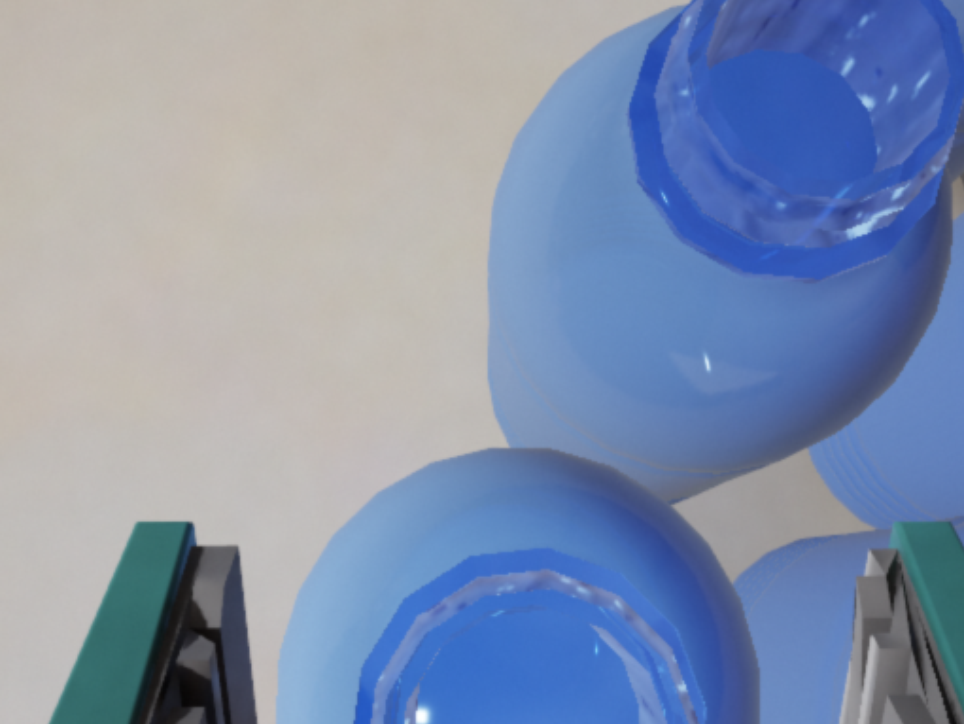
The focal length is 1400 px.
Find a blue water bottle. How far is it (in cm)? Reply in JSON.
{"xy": [700, 299], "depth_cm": 14.7}
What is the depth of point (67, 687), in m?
0.085
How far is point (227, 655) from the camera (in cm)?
9.3
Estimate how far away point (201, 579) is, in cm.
9.3
